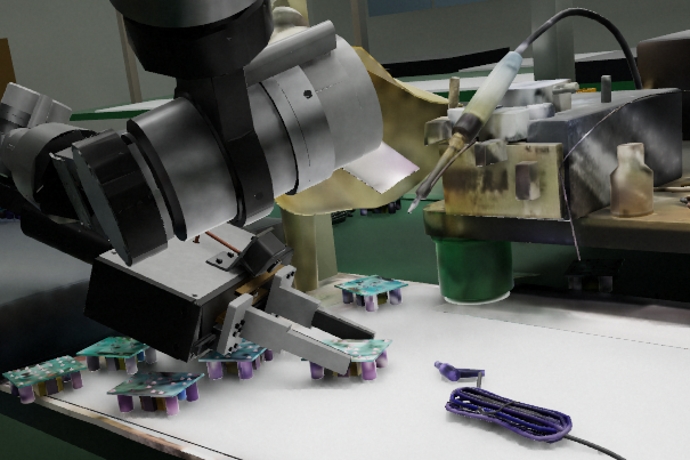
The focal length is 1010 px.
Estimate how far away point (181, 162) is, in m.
0.432
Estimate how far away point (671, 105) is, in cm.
78.3
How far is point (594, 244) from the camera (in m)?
0.722
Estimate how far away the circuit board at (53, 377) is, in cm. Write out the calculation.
Actual size ≈ 6.1 cm
Opposite edges: (10, 390), (85, 369)
Apparent size = √((85 − 10)² + (390 − 369)²) = 78 px
Depth = focal length × actual size / apparent size = 1010 × 6.1 / 78 = 79.0 cm
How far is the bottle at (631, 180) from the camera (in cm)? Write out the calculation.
Actual size ≈ 5.0 cm
Opposite edges: (631, 143), (631, 218)
Apparent size = 218 − 143 = 75 px
Depth = focal length × actual size / apparent size = 1010 × 5.0 / 75 = 67.3 cm
